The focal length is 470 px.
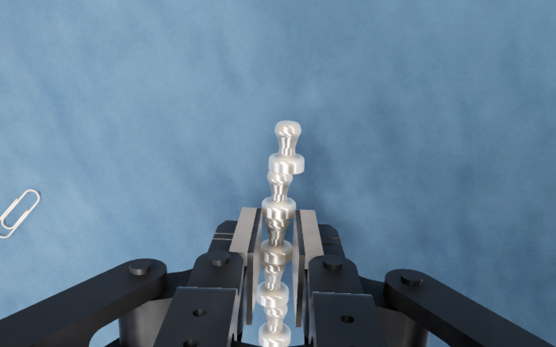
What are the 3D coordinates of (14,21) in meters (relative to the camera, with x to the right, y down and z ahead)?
(-0.096, -0.055, 0.169)

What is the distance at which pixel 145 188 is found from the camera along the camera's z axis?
187mm

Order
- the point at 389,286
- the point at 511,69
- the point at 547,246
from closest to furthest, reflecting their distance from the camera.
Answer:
the point at 389,286 → the point at 511,69 → the point at 547,246

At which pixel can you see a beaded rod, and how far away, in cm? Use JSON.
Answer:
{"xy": [275, 211], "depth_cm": 15.0}

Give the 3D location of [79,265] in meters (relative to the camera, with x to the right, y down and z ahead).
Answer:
(-0.084, 0.039, 0.197)

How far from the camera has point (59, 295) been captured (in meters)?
0.10

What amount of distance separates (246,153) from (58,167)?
7.5 cm

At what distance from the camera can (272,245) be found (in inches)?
6.17

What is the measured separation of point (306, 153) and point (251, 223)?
5.0cm

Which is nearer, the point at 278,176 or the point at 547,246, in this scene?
the point at 278,176

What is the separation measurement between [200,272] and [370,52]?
0.343 ft

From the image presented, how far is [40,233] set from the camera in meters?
0.19

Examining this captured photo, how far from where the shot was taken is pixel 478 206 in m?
0.19

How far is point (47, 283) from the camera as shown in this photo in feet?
0.66

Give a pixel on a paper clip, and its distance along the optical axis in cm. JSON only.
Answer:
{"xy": [3, 215], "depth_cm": 19.0}

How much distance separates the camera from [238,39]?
0.17 meters

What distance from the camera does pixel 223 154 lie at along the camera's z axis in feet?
0.60

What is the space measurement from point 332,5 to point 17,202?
14.6cm

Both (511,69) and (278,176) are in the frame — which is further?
(511,69)
